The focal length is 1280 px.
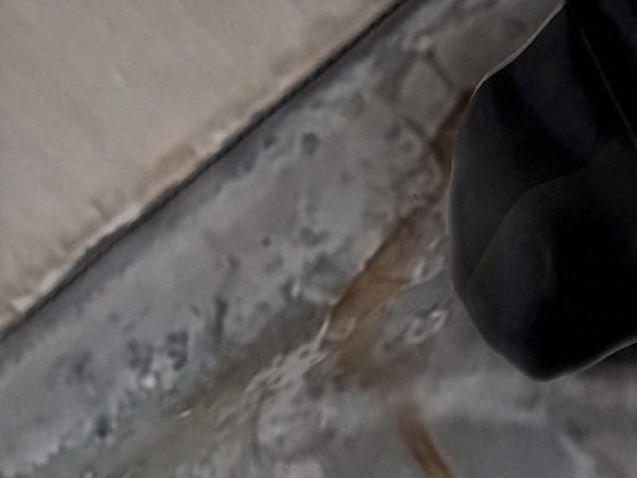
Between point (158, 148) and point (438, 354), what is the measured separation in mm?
102

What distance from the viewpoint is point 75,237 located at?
345 mm

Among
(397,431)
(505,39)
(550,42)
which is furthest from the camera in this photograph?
(505,39)

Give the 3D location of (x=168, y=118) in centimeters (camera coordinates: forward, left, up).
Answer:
(33.2, 3.9, 3.1)

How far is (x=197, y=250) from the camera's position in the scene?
33.8cm

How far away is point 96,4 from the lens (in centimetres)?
31.6

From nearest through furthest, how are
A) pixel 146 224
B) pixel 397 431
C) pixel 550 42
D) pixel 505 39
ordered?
pixel 550 42, pixel 397 431, pixel 505 39, pixel 146 224

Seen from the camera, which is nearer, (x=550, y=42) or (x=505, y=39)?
(x=550, y=42)

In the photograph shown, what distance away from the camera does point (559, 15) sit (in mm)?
262

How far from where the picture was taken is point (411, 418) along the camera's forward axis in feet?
0.908

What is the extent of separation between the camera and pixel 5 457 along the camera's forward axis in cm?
35.5

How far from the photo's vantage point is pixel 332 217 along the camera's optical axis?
1.079ft

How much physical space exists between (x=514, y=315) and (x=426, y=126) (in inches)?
4.24

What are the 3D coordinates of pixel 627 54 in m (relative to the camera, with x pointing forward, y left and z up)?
(0.249, -0.060, 0.036)

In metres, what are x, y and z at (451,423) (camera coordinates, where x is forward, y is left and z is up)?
(0.270, -0.028, -0.039)

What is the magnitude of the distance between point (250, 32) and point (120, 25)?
0.033 meters

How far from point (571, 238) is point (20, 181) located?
17.2 centimetres

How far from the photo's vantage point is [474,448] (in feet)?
0.882

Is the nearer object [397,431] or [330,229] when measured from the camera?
[397,431]

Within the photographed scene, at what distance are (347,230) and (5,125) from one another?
9.2 centimetres

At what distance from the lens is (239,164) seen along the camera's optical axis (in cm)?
33.4

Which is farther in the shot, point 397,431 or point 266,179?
point 266,179

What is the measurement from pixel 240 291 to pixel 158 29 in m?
0.071
